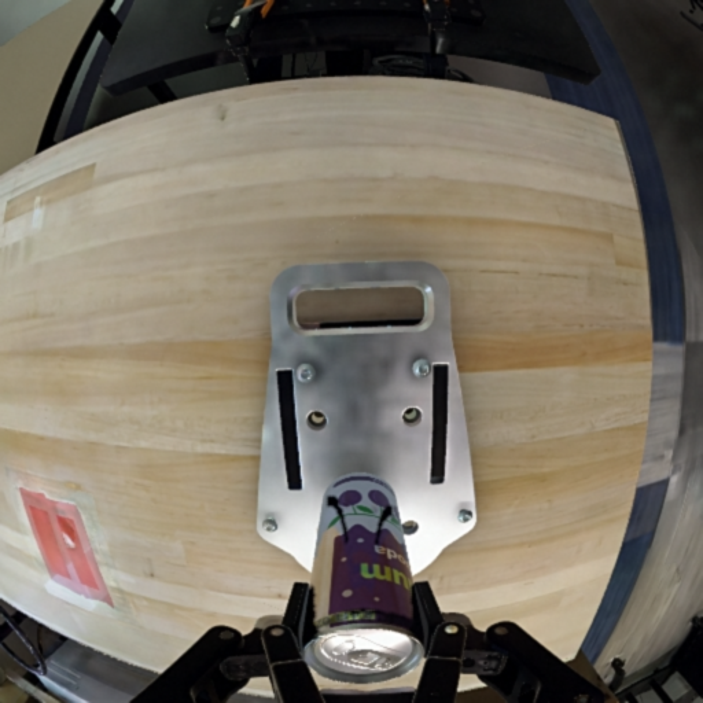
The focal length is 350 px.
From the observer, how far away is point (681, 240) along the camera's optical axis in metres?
0.990

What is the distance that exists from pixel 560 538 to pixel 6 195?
817mm

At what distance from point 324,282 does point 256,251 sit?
0.084 meters

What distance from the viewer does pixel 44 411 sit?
28.5 centimetres

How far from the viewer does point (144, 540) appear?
290mm

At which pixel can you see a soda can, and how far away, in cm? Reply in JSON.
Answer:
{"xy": [364, 526], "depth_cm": 16.6}

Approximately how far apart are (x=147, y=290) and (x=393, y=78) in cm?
31.4

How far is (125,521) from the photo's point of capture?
0.290 m

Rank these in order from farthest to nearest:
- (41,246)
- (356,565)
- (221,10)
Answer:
1. (41,246)
2. (221,10)
3. (356,565)

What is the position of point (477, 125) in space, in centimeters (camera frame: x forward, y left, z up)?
(27.2, -12.1, 21.8)

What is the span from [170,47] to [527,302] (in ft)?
1.514

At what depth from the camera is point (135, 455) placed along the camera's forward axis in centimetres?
28.6

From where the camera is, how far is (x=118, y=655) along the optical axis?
0.302 metres

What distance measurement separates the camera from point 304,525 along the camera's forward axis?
0.853 feet

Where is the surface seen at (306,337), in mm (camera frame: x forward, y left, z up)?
(240, 31, 10)

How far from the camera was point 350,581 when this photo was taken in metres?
0.126

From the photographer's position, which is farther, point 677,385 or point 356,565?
point 677,385

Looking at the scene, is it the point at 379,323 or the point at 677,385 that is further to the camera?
the point at 677,385
